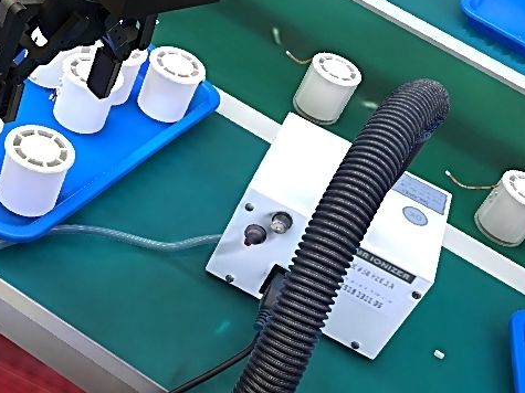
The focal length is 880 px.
The white cylindrical component at pixel [32, 189] — how long is it?
A) 12.3 cm B) 20.3 cm C) 7.5 cm
C) 7.5 cm
How wide is the white cylindrical component at pixel [32, 189], so I know how far to open the claw?
A) 5.0 cm B) 9.5 cm
A) 5.0 cm
how far the white air machine box at pixel [358, 282] from the white cylindrical component at pixel [32, 189]
A) 196.7 cm B) 101.0 cm C) 26.6 cm D) 51.8 cm
C) 26.6 cm
